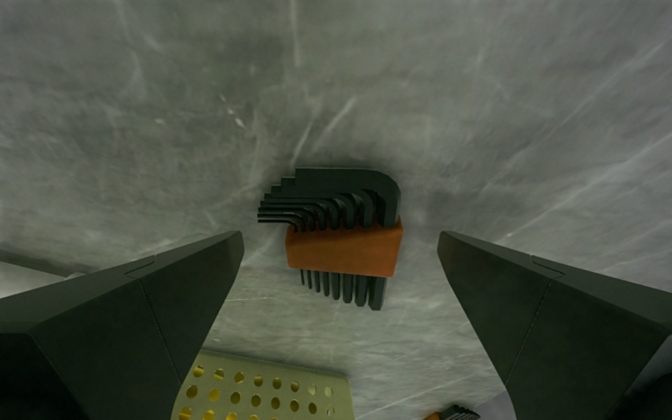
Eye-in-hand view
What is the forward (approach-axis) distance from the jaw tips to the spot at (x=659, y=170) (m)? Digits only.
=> 0.009
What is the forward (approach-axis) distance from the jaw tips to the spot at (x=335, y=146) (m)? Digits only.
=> 0.006
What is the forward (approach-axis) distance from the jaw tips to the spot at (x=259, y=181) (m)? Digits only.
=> 0.009
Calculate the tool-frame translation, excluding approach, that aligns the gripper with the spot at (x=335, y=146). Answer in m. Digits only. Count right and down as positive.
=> [-0.002, -0.036]
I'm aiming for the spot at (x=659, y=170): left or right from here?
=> right
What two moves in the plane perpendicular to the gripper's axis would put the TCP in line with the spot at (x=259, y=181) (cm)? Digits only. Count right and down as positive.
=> [-3.2, -2.1]
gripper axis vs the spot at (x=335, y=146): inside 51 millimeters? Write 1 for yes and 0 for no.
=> 1
